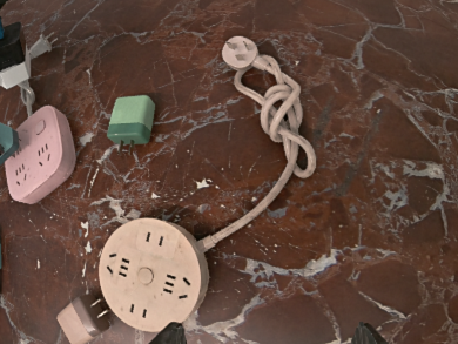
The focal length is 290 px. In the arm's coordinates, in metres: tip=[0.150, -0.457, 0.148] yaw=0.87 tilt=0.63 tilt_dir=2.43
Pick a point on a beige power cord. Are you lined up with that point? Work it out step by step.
Beige power cord: pixel (233, 51)
Where the gripper would land, going straight down: (272, 284)
Offset right in the image ~ -0.040 m
Offset up in the image ~ 0.224 m
Image right, in the arm's axes = (cos(yaw), sin(yaw)) = (cos(0.87), sin(0.87)) = (0.645, 0.764)
Image up, in the arm's axes = (-sin(yaw), cos(yaw)) = (-0.764, 0.645)
Move = offset right * image right + offset up * image up = -0.040 * (0.645, 0.764) + 0.224 * (-0.764, 0.645) = (-0.197, 0.114) m
Target = tip + move = (0.150, -0.457) + (-0.197, 0.114) = (-0.047, -0.343) m
Length of the move = sqrt((-0.197)**2 + 0.114**2) = 0.228 m
Lined up (within 0.02 m)? 0.228 >= 0.02, so no
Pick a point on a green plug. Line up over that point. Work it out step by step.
Green plug: pixel (123, 128)
Where the gripper would land, going straight down: (272, 284)
Offset right in the image ~ -0.144 m
Offset up in the image ~ 0.143 m
Image right, in the arm's axes = (cos(yaw), sin(yaw)) = (cos(0.87), sin(0.87)) = (0.645, 0.764)
Image up, in the arm's axes = (-sin(yaw), cos(yaw)) = (-0.764, 0.645)
Move = offset right * image right + offset up * image up = -0.144 * (0.645, 0.764) + 0.143 * (-0.764, 0.645) = (-0.202, -0.018) m
Target = tip + move = (0.150, -0.457) + (-0.202, -0.018) = (-0.052, -0.475) m
Length of the move = sqrt((-0.202)**2 + (-0.018)**2) = 0.203 m
Already lined up (within 0.02 m)? 0.203 >= 0.02, so no
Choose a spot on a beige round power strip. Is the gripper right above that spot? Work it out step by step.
Beige round power strip: pixel (147, 274)
Where the gripper would land, going straight down: (272, 284)
Offset right in the image ~ -0.106 m
Offset up in the image ~ 0.008 m
Image right, in the arm's axes = (cos(yaw), sin(yaw)) = (cos(0.87), sin(0.87)) = (0.645, 0.764)
Image up, in the arm's axes = (-sin(yaw), cos(yaw)) = (-0.764, 0.645)
Move = offset right * image right + offset up * image up = -0.106 * (0.645, 0.764) + 0.008 * (-0.764, 0.645) = (-0.074, -0.076) m
Target = tip + move = (0.150, -0.457) + (-0.074, -0.076) = (0.076, -0.533) m
Length of the move = sqrt((-0.074)**2 + (-0.076)**2) = 0.106 m
Lined up (within 0.02 m)? 0.106 >= 0.02, so no
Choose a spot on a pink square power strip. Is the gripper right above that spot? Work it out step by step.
Pink square power strip: pixel (42, 176)
Where the gripper would land, going straight down: (272, 284)
Offset right in the image ~ -0.244 m
Offset up in the image ~ 0.098 m
Image right, in the arm's axes = (cos(yaw), sin(yaw)) = (cos(0.87), sin(0.87)) = (0.645, 0.764)
Image up, in the arm's axes = (-sin(yaw), cos(yaw)) = (-0.764, 0.645)
Move = offset right * image right + offset up * image up = -0.244 * (0.645, 0.764) + 0.098 * (-0.764, 0.645) = (-0.232, -0.123) m
Target = tip + move = (0.150, -0.457) + (-0.232, -0.123) = (-0.082, -0.580) m
Length of the move = sqrt((-0.232)**2 + (-0.123)**2) = 0.263 m
Lined up (within 0.02 m)? 0.263 >= 0.02, so no
